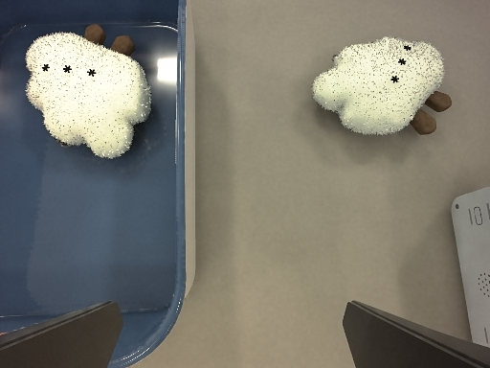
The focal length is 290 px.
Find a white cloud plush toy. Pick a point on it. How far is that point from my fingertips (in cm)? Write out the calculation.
Where the fingertips would meet: pixel (232, 310), depth ≈ 9.7 cm
White cloud plush toy: pixel (396, 84), depth ≈ 22.2 cm
Forward = object depth - fingertip depth = 22.2 - 9.7 = 12.5 cm
Right of the fingertips ≈ 11.9 cm
Down from the fingertips ≈ -11.7 cm
Total distance = √(forward² + right² + down²) = √(12.5² + 11.9² + (-11.7)²) = 20.9 cm
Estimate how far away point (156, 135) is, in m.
0.252
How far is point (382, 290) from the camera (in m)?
0.227
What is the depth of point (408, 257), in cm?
23.4
